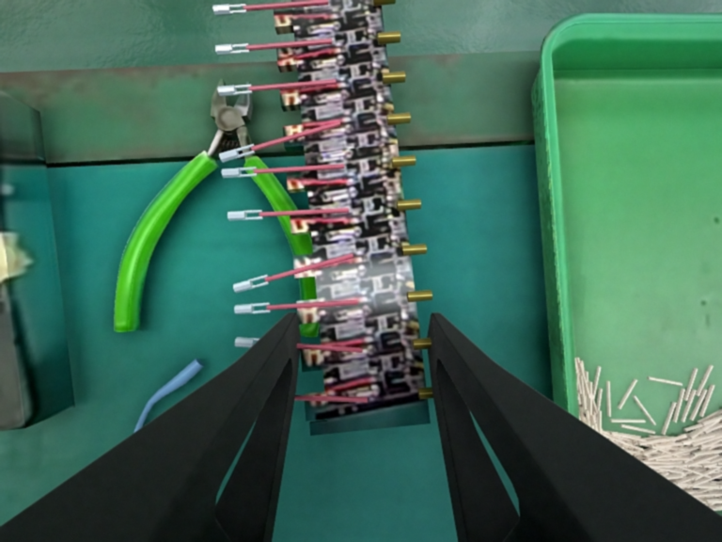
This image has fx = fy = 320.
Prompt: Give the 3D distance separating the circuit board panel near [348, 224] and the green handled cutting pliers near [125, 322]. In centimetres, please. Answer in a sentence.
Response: The Euclidean distance from the circuit board panel near [348, 224] to the green handled cutting pliers near [125, 322] measures 10.7 cm.

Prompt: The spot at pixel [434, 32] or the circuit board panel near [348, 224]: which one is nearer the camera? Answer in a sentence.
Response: From the camera's viewpoint, the closer of the spot at pixel [434, 32] and the circuit board panel near [348, 224] is the circuit board panel near [348, 224].

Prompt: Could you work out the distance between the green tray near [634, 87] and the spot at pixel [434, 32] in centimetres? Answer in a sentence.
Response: Going straight from the green tray near [634, 87] to the spot at pixel [434, 32] covers 10.2 cm.

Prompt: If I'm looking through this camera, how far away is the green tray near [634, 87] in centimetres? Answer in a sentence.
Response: The distance from the camera to the green tray near [634, 87] is 15.3 cm.

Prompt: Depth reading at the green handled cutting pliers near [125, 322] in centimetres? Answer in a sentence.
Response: The distance between the lens and the green handled cutting pliers near [125, 322] is 13.9 cm.

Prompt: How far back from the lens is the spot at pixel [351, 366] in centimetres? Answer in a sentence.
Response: The spot at pixel [351, 366] sits 10.9 cm from the camera.

